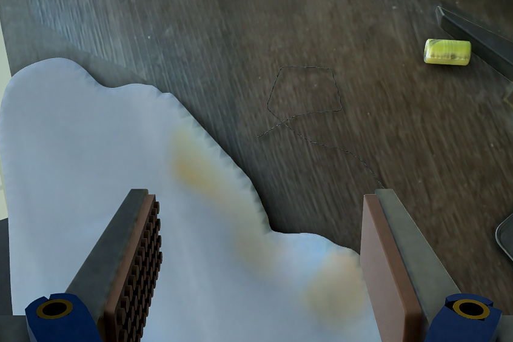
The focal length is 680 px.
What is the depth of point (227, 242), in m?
0.343
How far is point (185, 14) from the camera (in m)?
0.393
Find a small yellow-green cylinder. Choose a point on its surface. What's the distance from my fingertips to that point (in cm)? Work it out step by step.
Where the fingertips would meet: pixel (261, 222), depth ≈ 18.0 cm
Small yellow-green cylinder: pixel (452, 54), depth ≈ 35.9 cm
Forward = object depth - fingertip depth = 35.9 - 18.0 = 17.9 cm
Right of the fingertips ≈ 10.1 cm
Down from the fingertips ≈ -7.3 cm
Total distance = sqrt(forward^2 + right^2 + down^2) = sqrt(17.9^2 + 10.1^2 + (-7.3)^2) = 21.8 cm
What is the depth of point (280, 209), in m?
0.355
